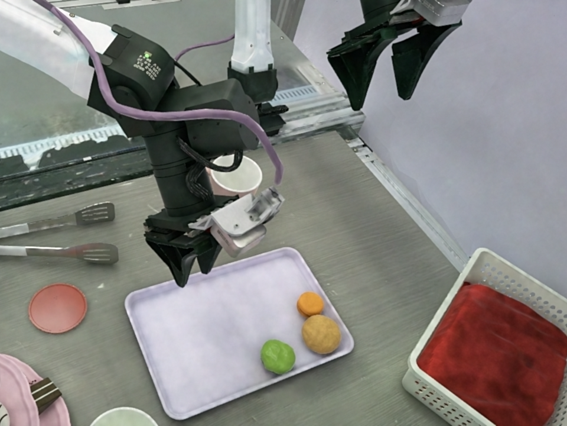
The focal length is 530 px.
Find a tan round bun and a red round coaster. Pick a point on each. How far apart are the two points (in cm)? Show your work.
Tan round bun: pixel (312, 329), depth ≈ 79.3 cm
Red round coaster: pixel (47, 312), depth ≈ 77.4 cm
Difference across the image ≈ 38.8 cm
Depth difference = 79.3 − 77.4 = 1.9 cm
Total distance = √(difference across the image² + depth difference²) = √(38.8² + 1.9²) = 38.8 cm
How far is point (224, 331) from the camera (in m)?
0.801
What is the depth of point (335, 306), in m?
0.864
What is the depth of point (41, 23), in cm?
50.0
